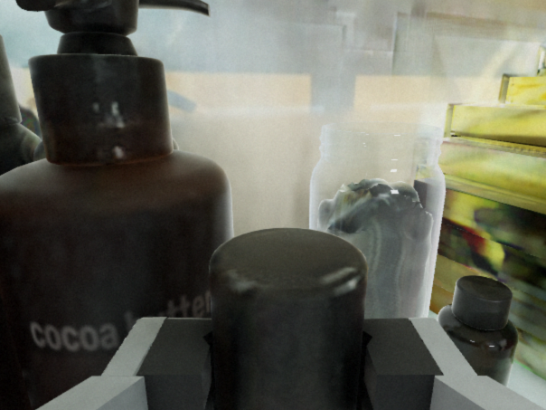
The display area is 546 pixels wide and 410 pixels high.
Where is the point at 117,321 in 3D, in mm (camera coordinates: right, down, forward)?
(-35, 26, 83)

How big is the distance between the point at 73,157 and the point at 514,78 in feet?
1.549

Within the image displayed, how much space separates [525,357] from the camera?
260 millimetres

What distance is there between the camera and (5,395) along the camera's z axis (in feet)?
0.317

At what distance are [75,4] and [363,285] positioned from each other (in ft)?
0.267

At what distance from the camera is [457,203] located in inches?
11.23

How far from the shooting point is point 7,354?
0.098 m

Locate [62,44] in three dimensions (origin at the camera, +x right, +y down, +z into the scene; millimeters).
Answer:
(-49, -38, 87)

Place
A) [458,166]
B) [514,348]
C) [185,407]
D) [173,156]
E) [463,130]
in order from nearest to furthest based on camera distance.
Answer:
[185,407] → [173,156] → [514,348] → [458,166] → [463,130]

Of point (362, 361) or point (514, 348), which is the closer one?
point (362, 361)

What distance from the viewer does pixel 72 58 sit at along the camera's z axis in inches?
3.15

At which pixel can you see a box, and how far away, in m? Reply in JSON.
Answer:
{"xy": [525, 267], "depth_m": 0.248}

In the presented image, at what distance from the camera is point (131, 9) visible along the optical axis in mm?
89

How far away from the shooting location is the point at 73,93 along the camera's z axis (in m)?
0.082

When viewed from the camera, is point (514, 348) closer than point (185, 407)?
No

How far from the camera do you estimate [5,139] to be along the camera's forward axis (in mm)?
179

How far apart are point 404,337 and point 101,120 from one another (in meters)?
0.078

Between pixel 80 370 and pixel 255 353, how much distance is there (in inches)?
2.20
